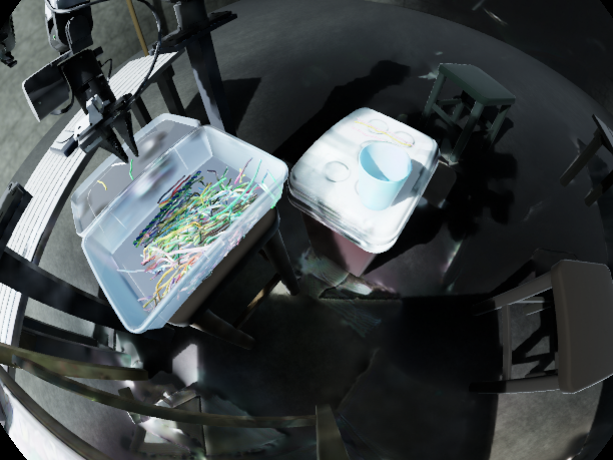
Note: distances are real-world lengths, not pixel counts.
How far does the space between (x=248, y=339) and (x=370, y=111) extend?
57.9 cm

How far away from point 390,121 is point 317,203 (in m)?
0.243

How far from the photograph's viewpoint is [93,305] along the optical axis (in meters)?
0.328

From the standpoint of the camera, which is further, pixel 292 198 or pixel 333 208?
pixel 292 198

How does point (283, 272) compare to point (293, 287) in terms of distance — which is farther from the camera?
point (293, 287)

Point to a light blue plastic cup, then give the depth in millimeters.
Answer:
(390, 170), 366 millimeters

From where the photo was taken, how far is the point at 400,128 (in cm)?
45.8

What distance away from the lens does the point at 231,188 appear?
1.176 feet

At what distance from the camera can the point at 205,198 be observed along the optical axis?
0.348m

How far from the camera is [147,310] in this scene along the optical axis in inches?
10.81

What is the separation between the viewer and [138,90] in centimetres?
25.2

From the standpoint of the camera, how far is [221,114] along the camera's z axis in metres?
0.566

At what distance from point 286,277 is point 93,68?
0.537 meters

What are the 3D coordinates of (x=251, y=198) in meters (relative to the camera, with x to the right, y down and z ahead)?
(-0.078, -0.044, 0.354)

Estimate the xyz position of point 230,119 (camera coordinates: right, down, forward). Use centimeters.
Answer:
(-20.3, -29.3, 61.2)

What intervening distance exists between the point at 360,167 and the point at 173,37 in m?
0.420

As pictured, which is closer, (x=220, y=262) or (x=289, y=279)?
(x=220, y=262)

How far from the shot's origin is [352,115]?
0.481 m
